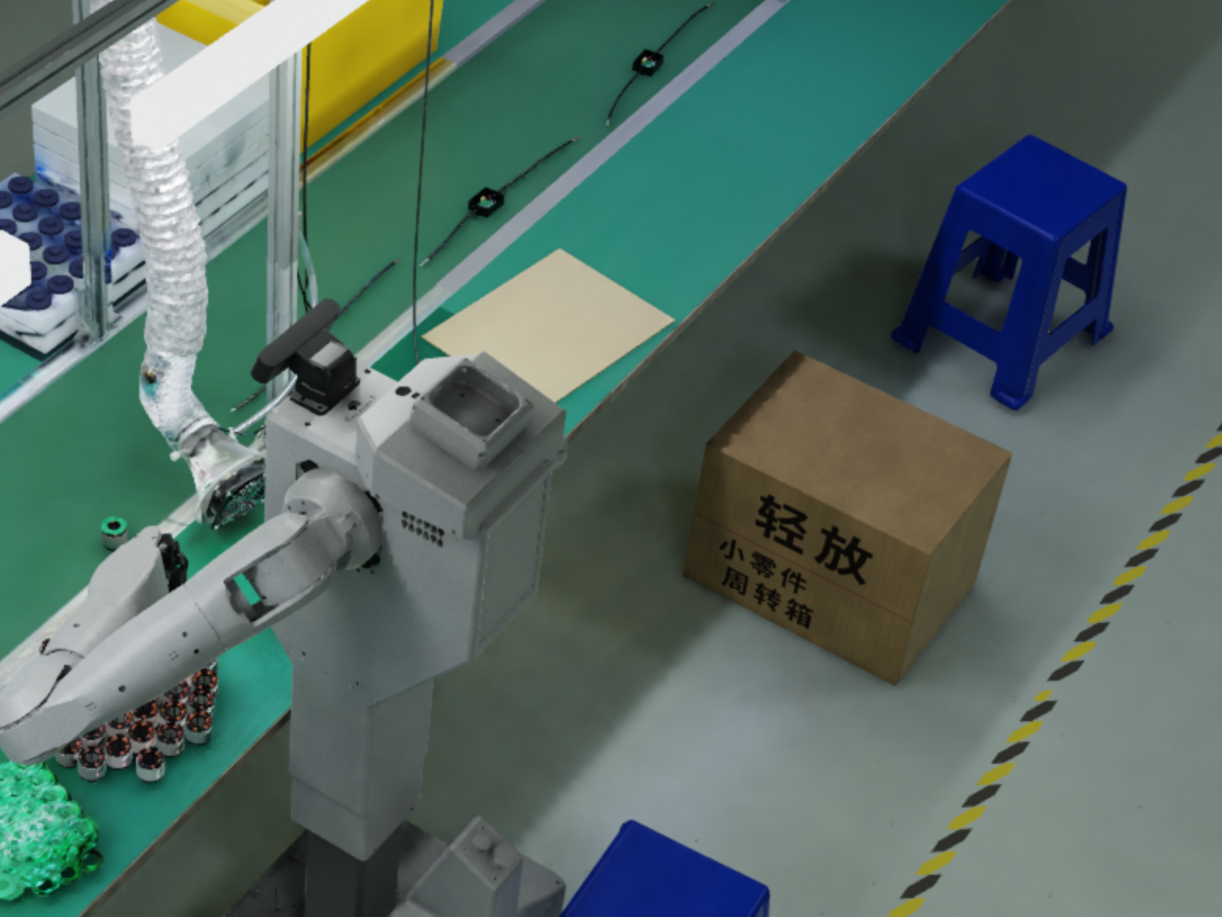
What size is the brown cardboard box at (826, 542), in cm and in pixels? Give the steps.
Physical span: about 53.9 cm
Edges: (786, 628), (894, 397)
Span in pixels = sqrt((894 - 786)^2 + (628 - 397)^2) = 255 px
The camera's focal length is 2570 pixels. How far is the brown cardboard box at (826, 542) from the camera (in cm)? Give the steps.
Distance from the camera = focal length * physical span / span in pixels = 2570 * 53.9 / 255 = 543.2 cm
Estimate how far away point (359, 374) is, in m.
3.79
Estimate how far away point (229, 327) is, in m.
4.91
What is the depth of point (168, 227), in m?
4.21
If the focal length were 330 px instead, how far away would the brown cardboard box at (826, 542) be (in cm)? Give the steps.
Distance from the camera = focal length * physical span / span in pixels = 330 * 53.9 / 255 = 69.8 cm
